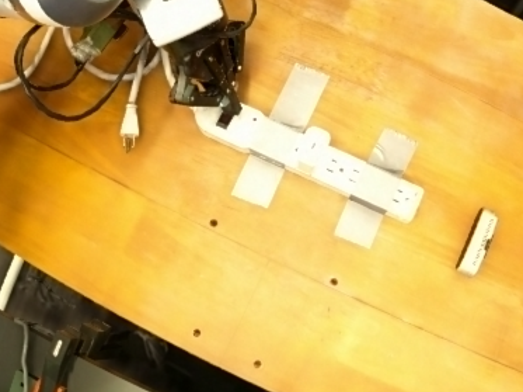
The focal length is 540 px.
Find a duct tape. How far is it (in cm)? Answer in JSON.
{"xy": [380, 177], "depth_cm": 63.2}
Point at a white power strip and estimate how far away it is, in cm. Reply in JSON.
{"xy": [345, 169], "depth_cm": 63.3}
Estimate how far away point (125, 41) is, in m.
0.674
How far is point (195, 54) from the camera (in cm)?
51.6
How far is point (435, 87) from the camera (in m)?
0.688
